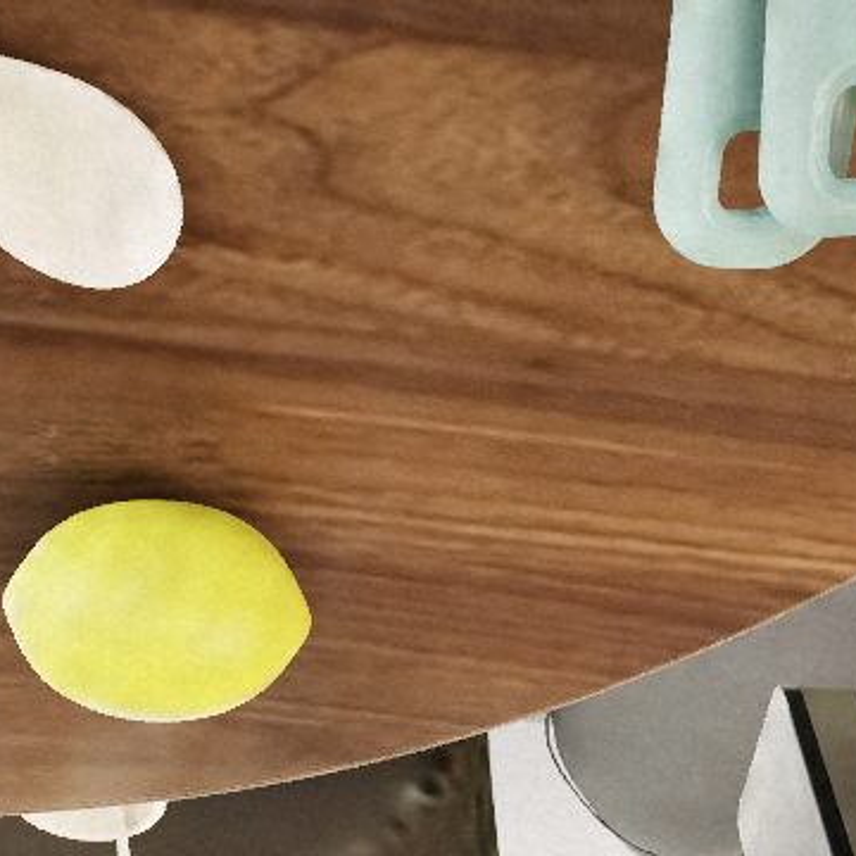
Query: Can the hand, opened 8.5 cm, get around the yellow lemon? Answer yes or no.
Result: Yes.
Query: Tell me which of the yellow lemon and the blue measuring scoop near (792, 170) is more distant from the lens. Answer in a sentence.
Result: From the camera's viewpoint, the farther of the yellow lemon and the blue measuring scoop near (792, 170) is the yellow lemon.
